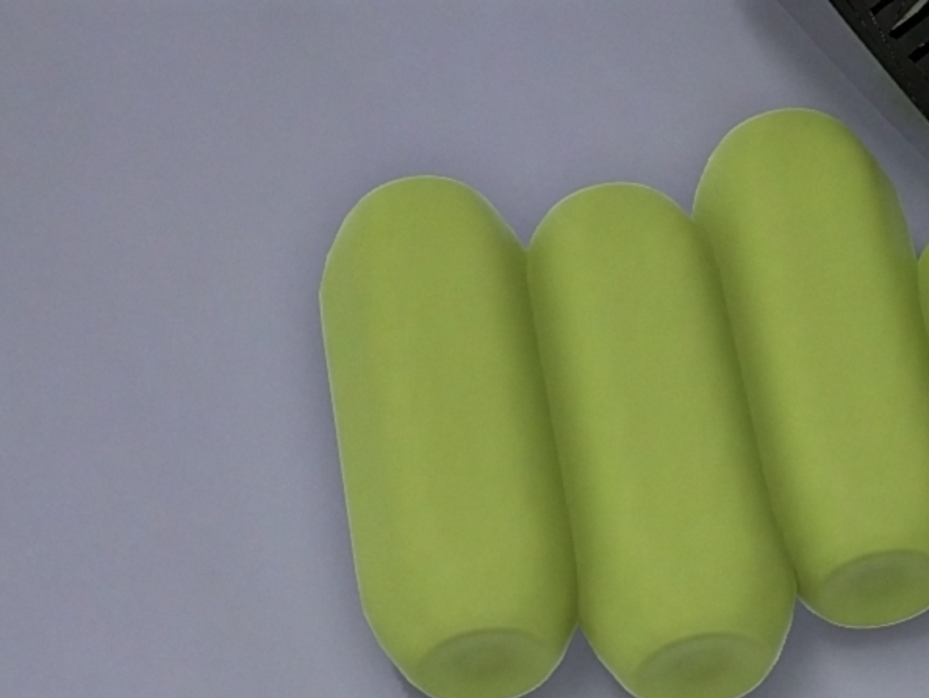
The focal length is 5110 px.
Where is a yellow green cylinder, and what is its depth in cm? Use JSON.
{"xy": [659, 492], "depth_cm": 46.5}
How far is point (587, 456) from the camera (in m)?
0.470
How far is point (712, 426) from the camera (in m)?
0.469
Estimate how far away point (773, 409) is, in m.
0.473
